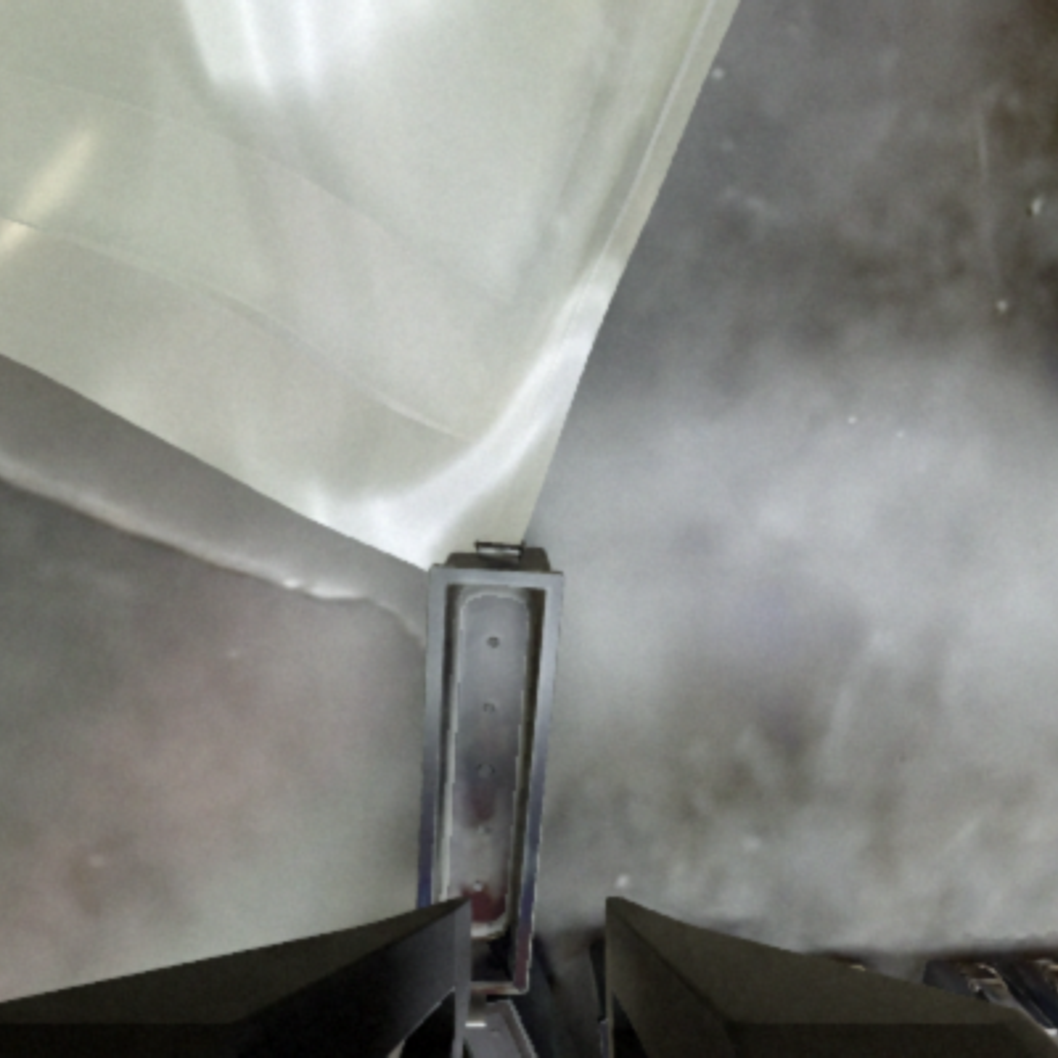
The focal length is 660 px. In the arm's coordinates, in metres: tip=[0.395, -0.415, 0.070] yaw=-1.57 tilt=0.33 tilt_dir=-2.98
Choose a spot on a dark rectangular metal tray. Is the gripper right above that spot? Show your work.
Dark rectangular metal tray: at (503, 739)
Where the gripper would land: (536, 714)
Gap right in the picture ≈ -0.009 m
Gap up in the picture ≈ -0.016 m
Picture right, in the arm's axes = (cos(yaw), sin(yaw)) = (cos(-1.57), sin(-1.57)) = (0.001, -1.000)
Picture up, in the arm's axes = (-sin(yaw), cos(yaw)) = (1.000, 0.001)
Move = gap right × picture right + gap up × picture up = -0.009 × (0.001, -1.000) + (-0.016) × (1.000, 0.001) = (-0.016, 0.009) m
Target = tip + move = (0.395, -0.415) + (-0.016, 0.009) = (0.379, -0.406) m
Length of the move = √((-0.016)² + 0.009²) = 0.018 m
Lined up (within 0.02 m)? 0.018 < 0.02, so yes
